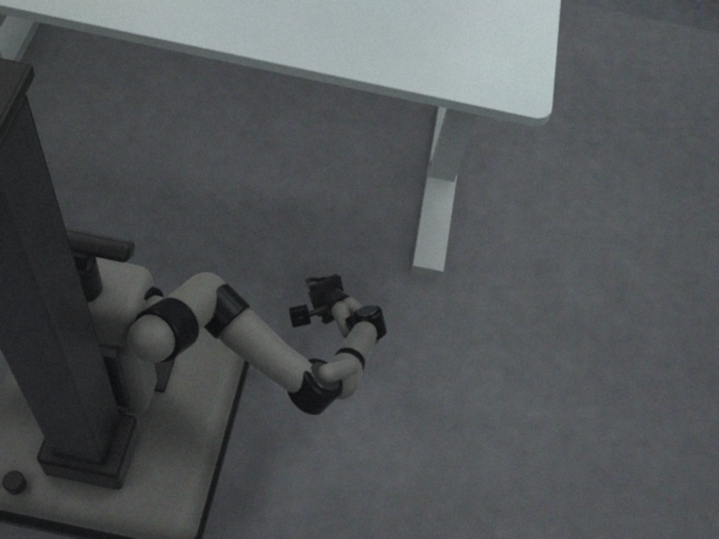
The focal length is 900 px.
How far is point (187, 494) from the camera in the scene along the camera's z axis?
1.779 m

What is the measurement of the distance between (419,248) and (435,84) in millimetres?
712

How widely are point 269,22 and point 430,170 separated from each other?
86.2 centimetres

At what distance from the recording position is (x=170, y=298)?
1.538 m

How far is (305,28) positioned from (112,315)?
0.665 metres

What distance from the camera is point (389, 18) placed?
69.88 inches

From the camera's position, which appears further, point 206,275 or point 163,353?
point 206,275

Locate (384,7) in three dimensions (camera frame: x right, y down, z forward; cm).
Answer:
(4.9, -52.0, 178.8)

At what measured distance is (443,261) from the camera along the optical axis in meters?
2.330

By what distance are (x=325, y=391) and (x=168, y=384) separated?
43.2cm

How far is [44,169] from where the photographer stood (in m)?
1.078

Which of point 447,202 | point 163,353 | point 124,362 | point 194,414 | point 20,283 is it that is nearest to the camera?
point 20,283

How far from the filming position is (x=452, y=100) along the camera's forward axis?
1.679m

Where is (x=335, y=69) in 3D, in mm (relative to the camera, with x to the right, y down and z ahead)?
(-45, -374, 1686)

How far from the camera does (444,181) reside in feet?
8.104

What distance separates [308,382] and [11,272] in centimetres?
64.2

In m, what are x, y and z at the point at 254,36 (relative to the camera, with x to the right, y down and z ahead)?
(-0.200, -0.443, 1.708)

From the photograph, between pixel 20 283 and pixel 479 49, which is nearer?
pixel 20 283

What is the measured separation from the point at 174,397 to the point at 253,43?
741 millimetres

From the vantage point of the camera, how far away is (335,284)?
2023 millimetres

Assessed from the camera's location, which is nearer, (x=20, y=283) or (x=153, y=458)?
(x=20, y=283)

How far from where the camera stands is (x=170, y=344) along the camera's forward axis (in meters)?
1.485

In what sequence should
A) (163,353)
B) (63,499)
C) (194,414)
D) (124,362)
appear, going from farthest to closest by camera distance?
(194,414) → (63,499) → (124,362) → (163,353)
